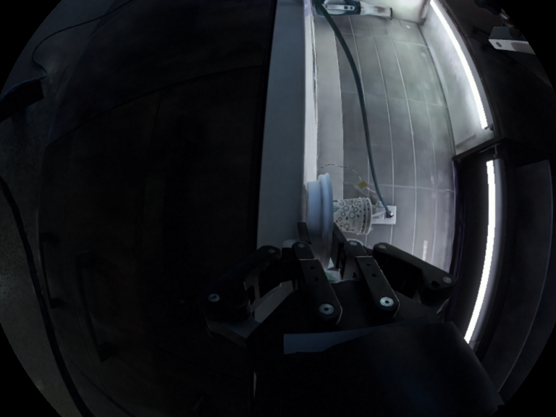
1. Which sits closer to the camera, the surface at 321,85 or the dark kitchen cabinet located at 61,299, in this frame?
the dark kitchen cabinet located at 61,299
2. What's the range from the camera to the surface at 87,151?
25.8cm
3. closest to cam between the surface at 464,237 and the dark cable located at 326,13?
the dark cable located at 326,13
